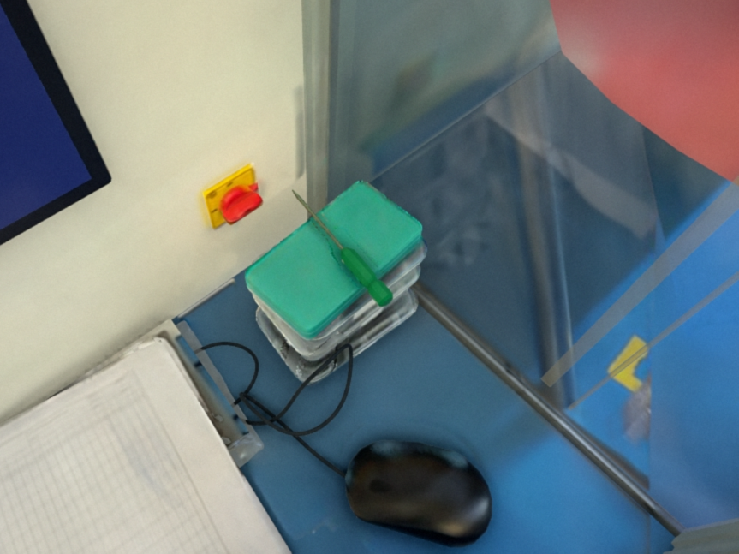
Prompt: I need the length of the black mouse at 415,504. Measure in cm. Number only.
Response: 11.1

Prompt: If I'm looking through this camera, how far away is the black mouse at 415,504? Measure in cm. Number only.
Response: 41.2

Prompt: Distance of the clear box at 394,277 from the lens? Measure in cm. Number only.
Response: 44.4

